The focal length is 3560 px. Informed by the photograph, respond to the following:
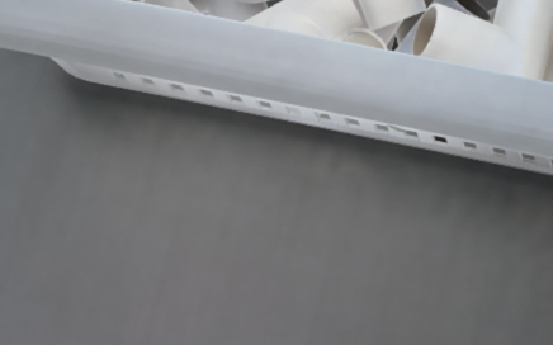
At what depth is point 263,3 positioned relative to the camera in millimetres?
1073

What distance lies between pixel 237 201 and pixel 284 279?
0.098ft

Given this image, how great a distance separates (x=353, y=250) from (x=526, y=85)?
149 mm

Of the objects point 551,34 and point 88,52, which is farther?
point 551,34

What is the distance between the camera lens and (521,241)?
1075 millimetres

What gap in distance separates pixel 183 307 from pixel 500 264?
0.096 metres

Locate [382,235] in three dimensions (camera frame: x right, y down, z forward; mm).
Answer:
(32, 19, 1078)

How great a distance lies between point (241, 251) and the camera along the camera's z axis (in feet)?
3.541

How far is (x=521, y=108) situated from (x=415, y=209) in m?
0.146

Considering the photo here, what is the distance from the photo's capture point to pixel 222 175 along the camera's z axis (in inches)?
42.89

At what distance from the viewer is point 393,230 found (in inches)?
42.47

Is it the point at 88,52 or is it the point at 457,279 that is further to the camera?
the point at 457,279

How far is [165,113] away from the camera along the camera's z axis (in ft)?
3.606

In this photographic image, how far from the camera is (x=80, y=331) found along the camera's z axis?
1.072 m

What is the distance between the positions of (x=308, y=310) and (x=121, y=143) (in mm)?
81

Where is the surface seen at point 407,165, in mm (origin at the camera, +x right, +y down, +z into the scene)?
(40, -2, 1087)

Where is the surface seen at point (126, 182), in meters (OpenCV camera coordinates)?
(-0.046, 0.003, 1.091)

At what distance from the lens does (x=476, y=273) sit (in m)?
1.071

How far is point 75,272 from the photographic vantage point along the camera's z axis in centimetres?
108.0

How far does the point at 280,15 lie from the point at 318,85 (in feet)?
0.353
